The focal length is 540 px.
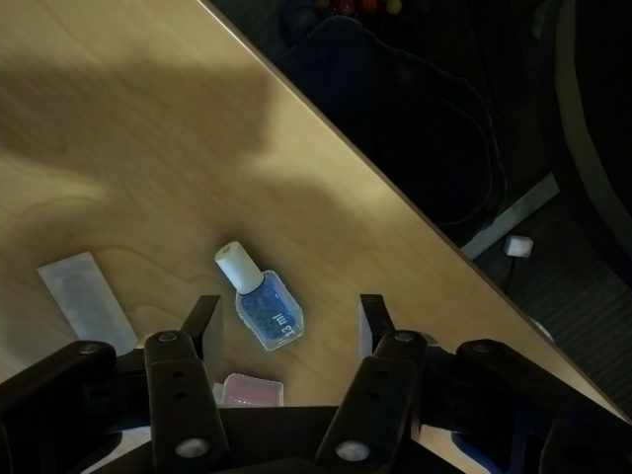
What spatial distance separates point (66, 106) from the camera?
0.290 meters

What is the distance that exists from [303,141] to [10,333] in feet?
0.747

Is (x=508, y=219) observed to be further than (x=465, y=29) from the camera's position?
Yes

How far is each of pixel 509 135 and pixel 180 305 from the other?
917 millimetres

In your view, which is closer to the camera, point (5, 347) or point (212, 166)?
point (212, 166)

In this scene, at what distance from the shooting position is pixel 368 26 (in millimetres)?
986

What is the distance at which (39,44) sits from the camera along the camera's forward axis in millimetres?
276

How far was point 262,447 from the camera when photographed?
99 mm

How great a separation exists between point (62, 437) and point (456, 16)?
1017mm

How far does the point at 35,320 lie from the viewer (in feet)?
1.137

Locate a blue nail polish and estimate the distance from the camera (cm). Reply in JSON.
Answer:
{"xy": [272, 305], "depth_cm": 32.1}

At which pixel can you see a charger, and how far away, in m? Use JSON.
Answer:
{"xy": [519, 247], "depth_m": 1.175}

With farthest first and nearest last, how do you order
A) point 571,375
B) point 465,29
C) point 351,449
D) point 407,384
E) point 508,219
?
1. point 508,219
2. point 465,29
3. point 571,375
4. point 407,384
5. point 351,449

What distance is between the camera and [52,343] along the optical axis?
0.355m

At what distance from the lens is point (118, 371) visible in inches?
5.28

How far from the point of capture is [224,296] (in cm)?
34.8

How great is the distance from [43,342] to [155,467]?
31.1 cm

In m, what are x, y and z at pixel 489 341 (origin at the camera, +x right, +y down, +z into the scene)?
(0.044, 0.027, 0.139)

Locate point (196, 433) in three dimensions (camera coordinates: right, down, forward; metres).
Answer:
(-0.020, 0.033, 0.091)
